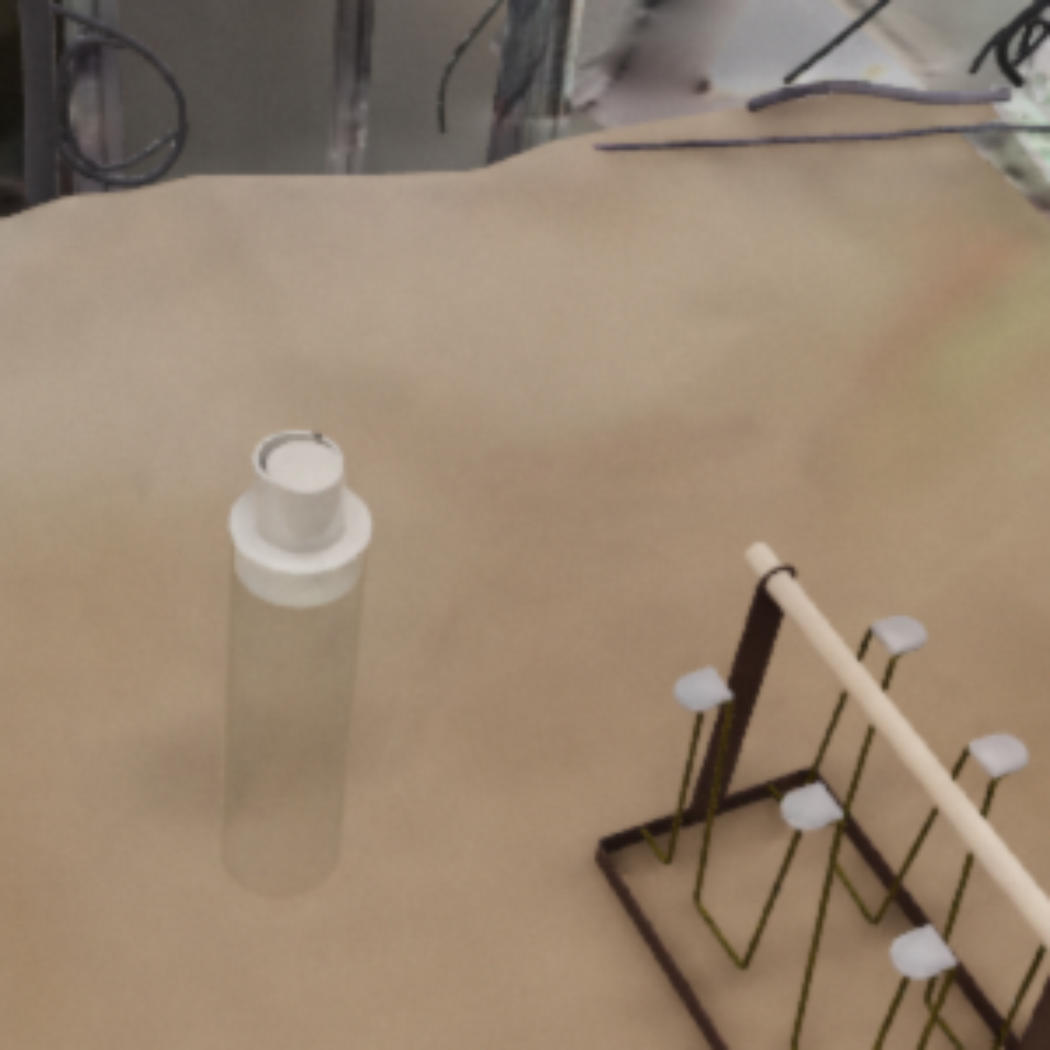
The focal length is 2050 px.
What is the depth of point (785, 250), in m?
1.435
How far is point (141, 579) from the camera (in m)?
1.134
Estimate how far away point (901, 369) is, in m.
1.341
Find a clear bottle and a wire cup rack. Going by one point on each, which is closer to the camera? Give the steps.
Clear bottle: at (271, 768), depth ≈ 91.6 cm
Wire cup rack: at (1044, 1027), depth ≈ 80.8 cm
Depths: 80.8 < 91.6
Closer to the camera: wire cup rack
